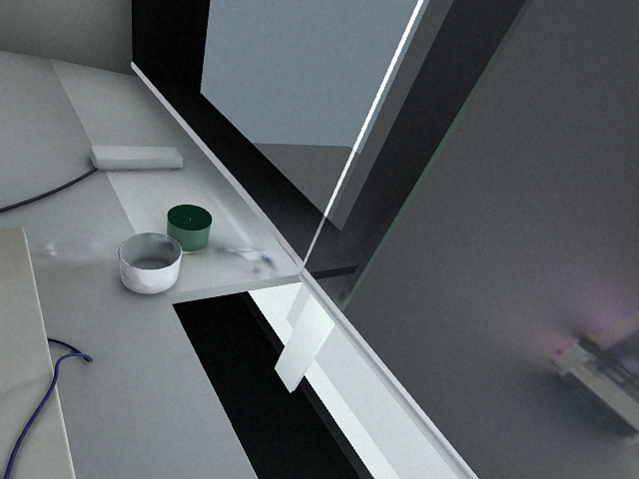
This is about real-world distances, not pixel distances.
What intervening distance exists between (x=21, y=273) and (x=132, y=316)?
0.465ft

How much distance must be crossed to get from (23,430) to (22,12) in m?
1.281

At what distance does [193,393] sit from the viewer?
0.405m

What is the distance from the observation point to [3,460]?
243 mm

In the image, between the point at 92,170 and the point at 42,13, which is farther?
the point at 42,13

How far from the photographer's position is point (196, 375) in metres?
0.423

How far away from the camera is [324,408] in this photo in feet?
3.633

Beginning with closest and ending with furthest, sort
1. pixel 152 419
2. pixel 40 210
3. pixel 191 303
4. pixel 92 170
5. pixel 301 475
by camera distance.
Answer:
pixel 152 419, pixel 40 210, pixel 92 170, pixel 301 475, pixel 191 303

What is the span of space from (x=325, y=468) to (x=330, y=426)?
0.407ft

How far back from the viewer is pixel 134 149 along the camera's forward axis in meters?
0.735

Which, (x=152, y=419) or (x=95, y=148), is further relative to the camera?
(x=95, y=148)

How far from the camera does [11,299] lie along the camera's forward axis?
335 mm

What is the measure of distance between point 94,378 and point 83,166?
512mm

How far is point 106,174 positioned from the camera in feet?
2.233

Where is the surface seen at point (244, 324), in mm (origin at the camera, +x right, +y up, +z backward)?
(-317, -359, -1267)

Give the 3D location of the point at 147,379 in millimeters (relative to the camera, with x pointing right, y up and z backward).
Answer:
(-228, -185, -398)

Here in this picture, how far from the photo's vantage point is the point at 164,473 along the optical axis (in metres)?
0.335
